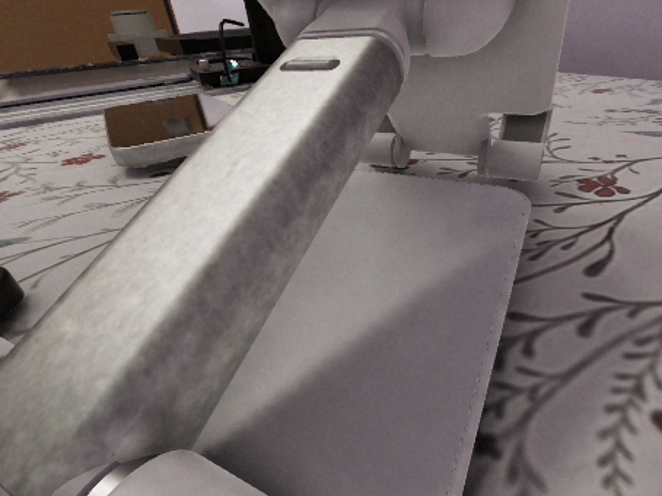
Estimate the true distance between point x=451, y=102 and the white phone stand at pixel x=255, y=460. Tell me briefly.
approx 9.4 cm
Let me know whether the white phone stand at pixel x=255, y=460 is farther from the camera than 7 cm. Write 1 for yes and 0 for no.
0
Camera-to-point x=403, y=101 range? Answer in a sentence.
It's roughly 10.3 cm from the lens.
